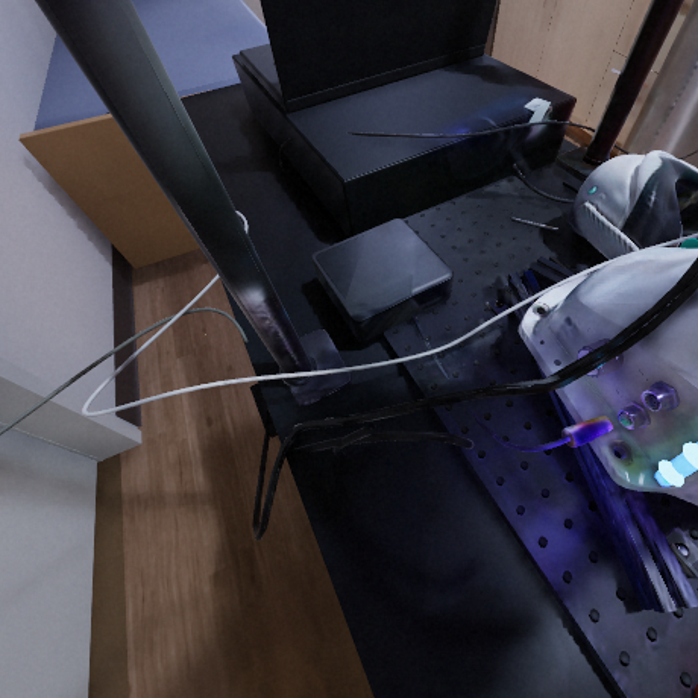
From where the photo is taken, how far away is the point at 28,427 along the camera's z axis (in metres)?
0.98

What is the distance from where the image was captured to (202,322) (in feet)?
4.82

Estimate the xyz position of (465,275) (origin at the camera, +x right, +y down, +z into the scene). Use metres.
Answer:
(0.143, -0.087, 0.393)

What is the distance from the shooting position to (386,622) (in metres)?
0.24

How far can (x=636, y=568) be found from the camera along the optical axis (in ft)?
0.67

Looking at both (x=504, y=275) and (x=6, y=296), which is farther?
(x=6, y=296)

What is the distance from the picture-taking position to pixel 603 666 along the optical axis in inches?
7.83

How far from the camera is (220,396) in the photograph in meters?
1.26

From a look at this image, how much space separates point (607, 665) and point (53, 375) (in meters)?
1.22

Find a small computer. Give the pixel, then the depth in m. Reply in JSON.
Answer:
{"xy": [352, 273], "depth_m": 0.369}

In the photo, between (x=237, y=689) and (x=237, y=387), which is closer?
(x=237, y=689)

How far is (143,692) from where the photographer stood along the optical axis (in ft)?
2.80

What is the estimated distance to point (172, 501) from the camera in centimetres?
108.9

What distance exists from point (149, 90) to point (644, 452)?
1.122 feet

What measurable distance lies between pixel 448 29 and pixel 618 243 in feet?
1.35

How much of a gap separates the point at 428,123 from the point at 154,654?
1256 mm

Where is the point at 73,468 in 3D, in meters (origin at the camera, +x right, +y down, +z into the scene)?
(-0.759, 0.342, 1.098)

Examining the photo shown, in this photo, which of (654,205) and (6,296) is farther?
(6,296)
